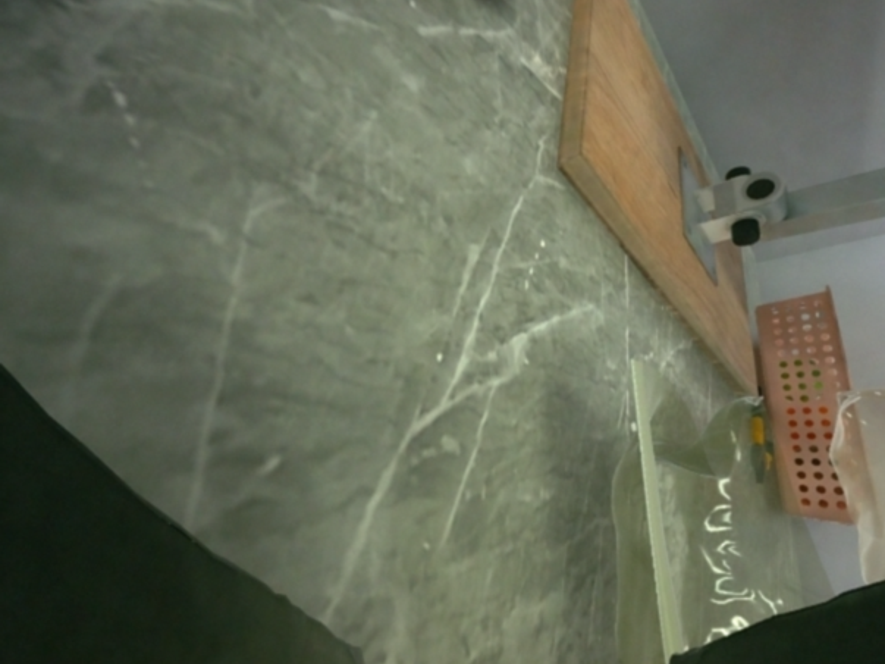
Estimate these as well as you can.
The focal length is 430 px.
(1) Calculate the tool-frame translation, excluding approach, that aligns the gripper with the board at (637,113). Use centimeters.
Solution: 11.7 cm to the right, then 21.0 cm up
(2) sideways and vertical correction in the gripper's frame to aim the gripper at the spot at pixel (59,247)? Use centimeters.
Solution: 8.1 cm to the left, then 6.0 cm up
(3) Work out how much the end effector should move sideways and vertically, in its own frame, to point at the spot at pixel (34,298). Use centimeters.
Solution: 8.2 cm to the left, then 5.1 cm up
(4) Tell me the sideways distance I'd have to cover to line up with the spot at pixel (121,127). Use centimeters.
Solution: 7.8 cm to the left
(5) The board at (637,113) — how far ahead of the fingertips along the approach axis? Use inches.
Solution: approximately 9.8 in
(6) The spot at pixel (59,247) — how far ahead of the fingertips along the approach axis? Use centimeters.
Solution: approximately 1.4 cm
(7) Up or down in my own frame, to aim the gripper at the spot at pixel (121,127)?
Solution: up
